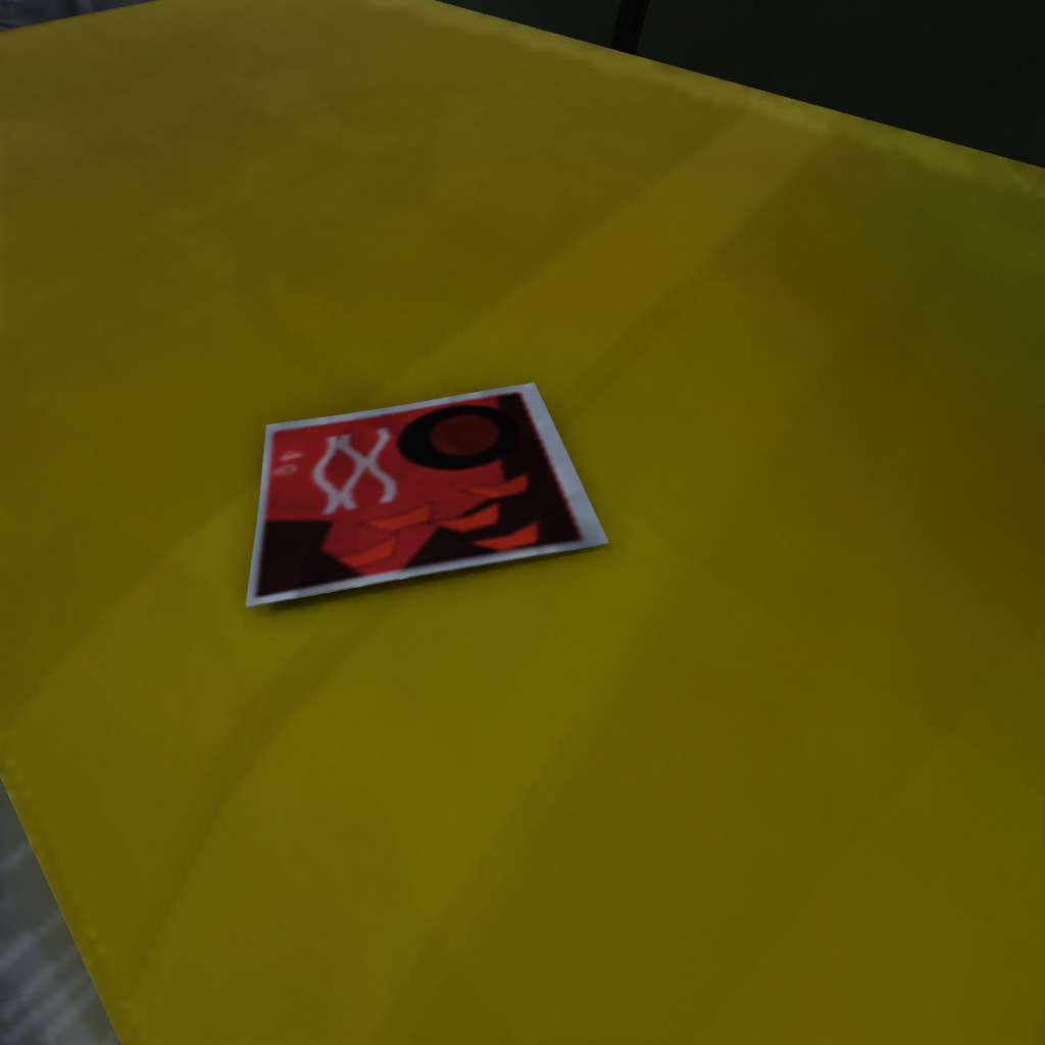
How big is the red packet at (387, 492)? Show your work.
True size ≈ 6.5 cm
Edges: (257, 516), (571, 460)
Size in pixels = sqrt((571 - 257)^2 + (516 - 460)^2) = 319 px
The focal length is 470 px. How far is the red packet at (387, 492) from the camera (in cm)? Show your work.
Distance from the camera = focal length * true size / size in pixels = 470 * 6.5 / 319 = 9.6 cm
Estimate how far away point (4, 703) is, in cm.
7.9
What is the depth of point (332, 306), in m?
0.137
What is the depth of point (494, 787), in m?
0.073
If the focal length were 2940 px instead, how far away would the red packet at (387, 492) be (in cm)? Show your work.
Distance from the camera = focal length * true size / size in pixels = 2940 * 6.5 / 319 = 59.9 cm
